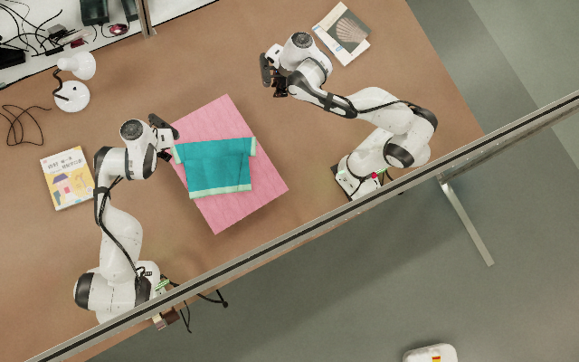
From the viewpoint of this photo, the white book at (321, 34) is 2.6 m away.
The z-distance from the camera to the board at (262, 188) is 2.4 m.
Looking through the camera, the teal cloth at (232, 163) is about 2.3 m away.
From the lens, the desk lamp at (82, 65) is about 2.2 m away.
